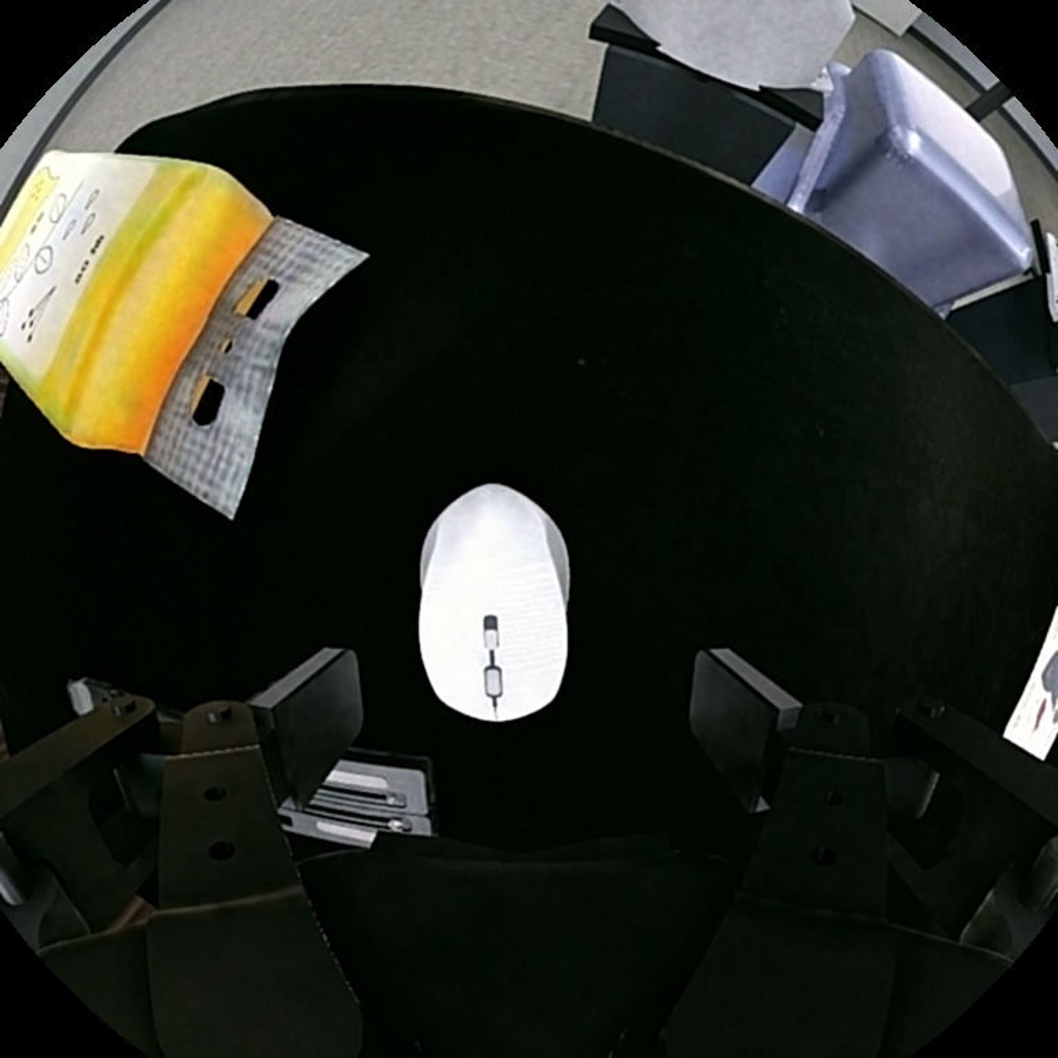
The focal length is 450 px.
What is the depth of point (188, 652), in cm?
19.3
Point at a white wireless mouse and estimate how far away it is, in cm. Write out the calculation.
Pixel: (515, 621)
Edges: (421, 600), (567, 603)
Size in pixels = √((567 - 421)² + (603 - 600)²) = 146 px
Real size ≈ 5.6 cm
Depth = focal length · real size / size in pixels = 450 · 5.6 / 146 = 17.3 cm
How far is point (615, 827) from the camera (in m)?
0.20
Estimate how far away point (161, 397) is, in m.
0.15
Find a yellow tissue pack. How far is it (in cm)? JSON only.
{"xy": [154, 284], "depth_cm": 11.3}
